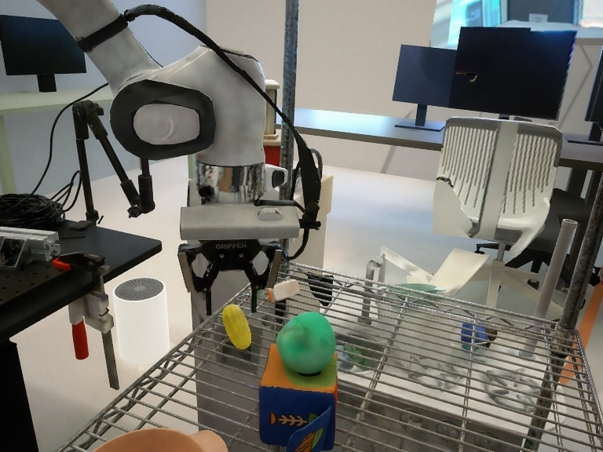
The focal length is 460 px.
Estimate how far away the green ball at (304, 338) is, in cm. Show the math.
True size ≈ 5.9 cm
Opposite edges: (294, 317), (320, 370)
Size in pixels = √((320 − 294)² + (370 − 317)²) = 59 px
Depth = focal length × true size / size in pixels = 460 × 5.9 / 59 = 46.0 cm
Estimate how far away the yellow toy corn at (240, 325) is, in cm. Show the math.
True size ≈ 3.2 cm
Opposite edges: (226, 330), (248, 323)
Size in pixels = √((248 − 226)² + (330 − 323)²) = 23 px
Depth = focal length × true size / size in pixels = 460 × 3.2 / 23 = 64.0 cm
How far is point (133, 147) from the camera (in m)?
0.50
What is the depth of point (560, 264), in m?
1.01
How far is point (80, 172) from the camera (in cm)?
93.3
